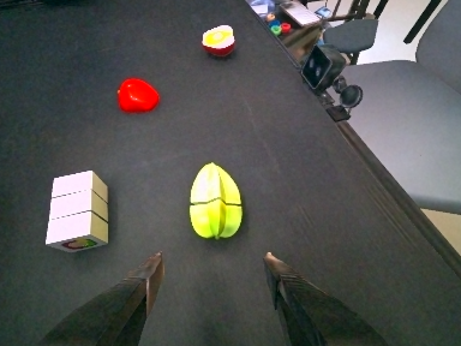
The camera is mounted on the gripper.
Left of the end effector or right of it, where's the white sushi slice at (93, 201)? left
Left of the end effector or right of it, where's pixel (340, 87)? right
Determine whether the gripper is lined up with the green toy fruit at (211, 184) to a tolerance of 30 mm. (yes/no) yes
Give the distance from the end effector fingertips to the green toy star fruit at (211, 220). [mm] about 52 mm
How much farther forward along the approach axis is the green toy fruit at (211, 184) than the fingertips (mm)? about 78 mm
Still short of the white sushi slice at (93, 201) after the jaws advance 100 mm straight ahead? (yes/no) no
